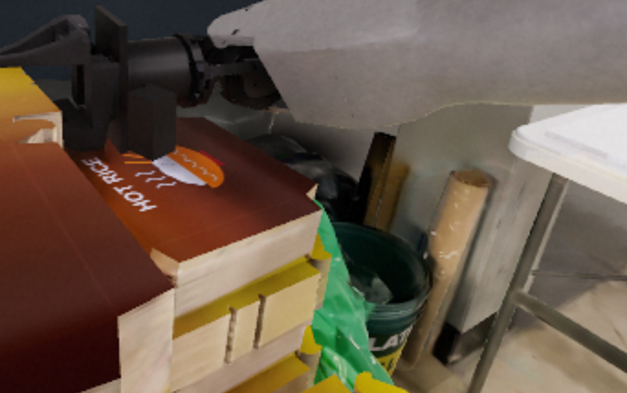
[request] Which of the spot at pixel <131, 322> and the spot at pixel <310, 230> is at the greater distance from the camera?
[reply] the spot at pixel <310, 230>
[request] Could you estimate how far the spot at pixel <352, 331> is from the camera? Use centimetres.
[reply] about 116.1 centimeters
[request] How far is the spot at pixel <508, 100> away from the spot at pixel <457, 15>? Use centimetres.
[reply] about 6.4 centimeters
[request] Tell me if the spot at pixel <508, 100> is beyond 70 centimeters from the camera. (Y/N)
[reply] N
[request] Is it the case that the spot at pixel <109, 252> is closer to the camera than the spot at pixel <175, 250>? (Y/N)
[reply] Y
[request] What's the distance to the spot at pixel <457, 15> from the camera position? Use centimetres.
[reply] about 38.5 centimeters
